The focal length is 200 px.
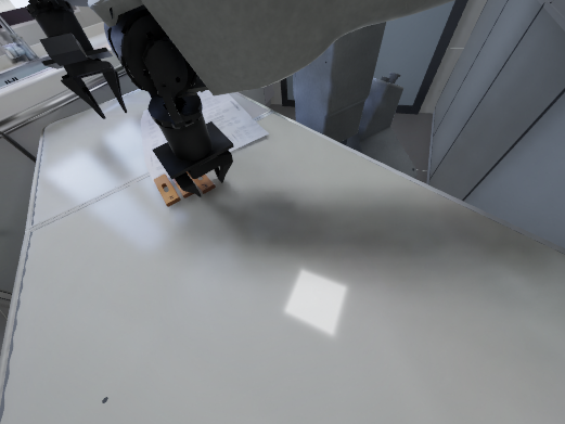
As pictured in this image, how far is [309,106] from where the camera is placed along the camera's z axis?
25.54 inches

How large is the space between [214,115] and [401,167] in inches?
29.35

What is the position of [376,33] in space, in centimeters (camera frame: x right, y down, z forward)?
(21.9, -44.5, 51.3)

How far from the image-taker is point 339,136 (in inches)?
27.61

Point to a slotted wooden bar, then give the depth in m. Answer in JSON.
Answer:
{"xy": [168, 196], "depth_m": 0.359}

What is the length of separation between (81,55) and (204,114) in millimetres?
302

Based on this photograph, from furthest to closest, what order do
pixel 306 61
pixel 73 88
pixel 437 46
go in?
pixel 437 46 > pixel 73 88 > pixel 306 61

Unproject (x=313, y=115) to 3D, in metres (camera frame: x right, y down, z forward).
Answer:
(0.091, -0.326, 0.651)

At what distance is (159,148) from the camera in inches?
11.02

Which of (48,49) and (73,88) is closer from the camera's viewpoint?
(48,49)

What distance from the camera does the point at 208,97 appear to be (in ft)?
2.076

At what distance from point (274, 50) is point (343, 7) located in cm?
5.0

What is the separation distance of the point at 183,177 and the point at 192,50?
177 mm

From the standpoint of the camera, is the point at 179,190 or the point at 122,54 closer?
the point at 122,54

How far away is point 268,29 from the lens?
14.1cm

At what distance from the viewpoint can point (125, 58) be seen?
14.9 centimetres

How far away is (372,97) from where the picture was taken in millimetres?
769

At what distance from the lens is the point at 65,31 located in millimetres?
294
